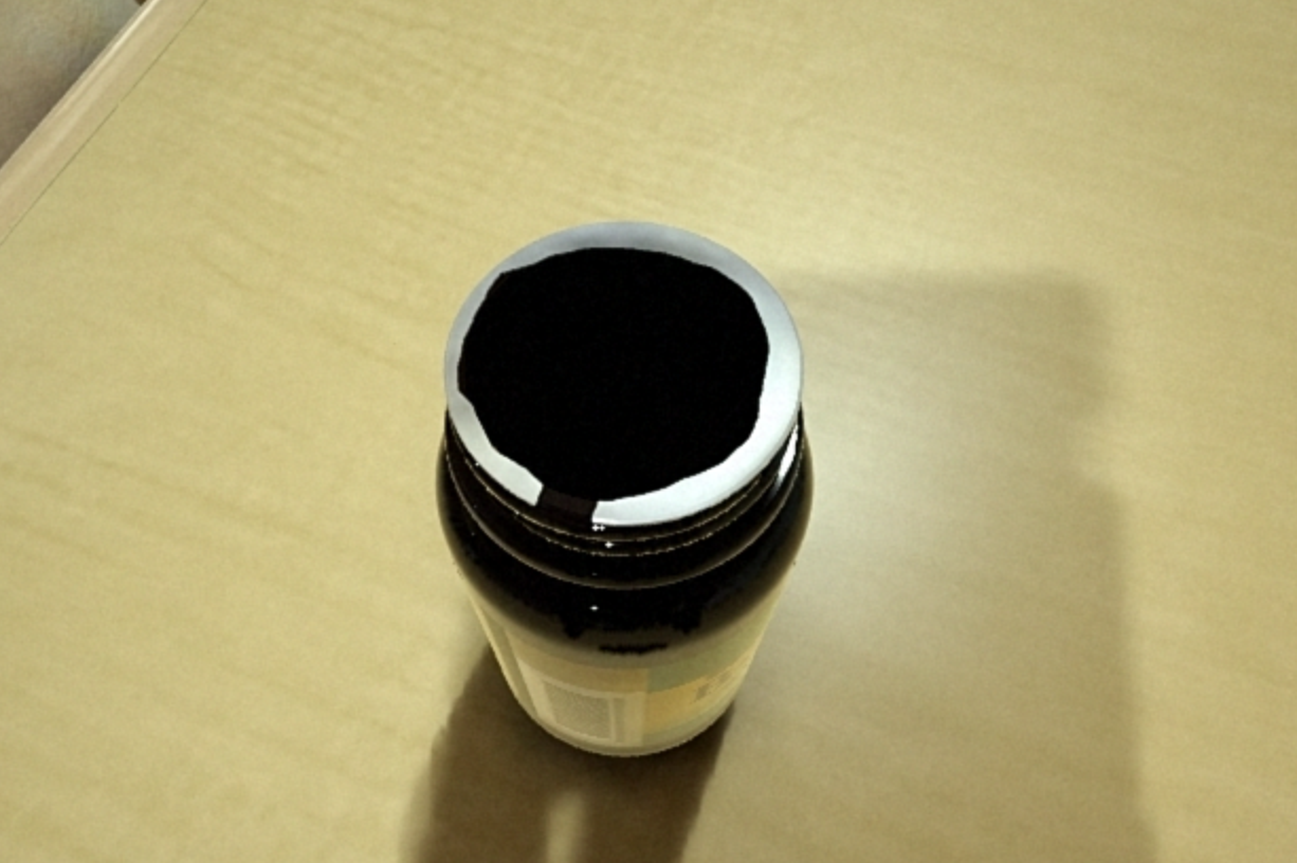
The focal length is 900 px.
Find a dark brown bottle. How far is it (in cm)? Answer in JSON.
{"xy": [618, 597], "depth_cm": 9.9}
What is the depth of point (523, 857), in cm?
15.6
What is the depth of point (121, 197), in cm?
21.3
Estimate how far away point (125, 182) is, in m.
0.215
